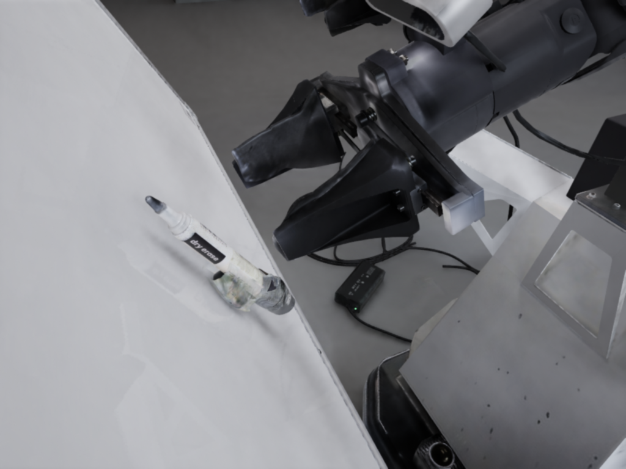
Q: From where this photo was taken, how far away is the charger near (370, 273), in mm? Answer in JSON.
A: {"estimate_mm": 1345}
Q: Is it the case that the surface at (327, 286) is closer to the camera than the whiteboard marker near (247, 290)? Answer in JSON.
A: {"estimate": false}
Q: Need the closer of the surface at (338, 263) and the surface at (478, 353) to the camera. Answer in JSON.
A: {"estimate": "surface at (478, 353)"}
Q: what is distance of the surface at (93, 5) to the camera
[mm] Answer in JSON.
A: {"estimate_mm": 595}
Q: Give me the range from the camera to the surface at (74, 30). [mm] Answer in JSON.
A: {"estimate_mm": 380}
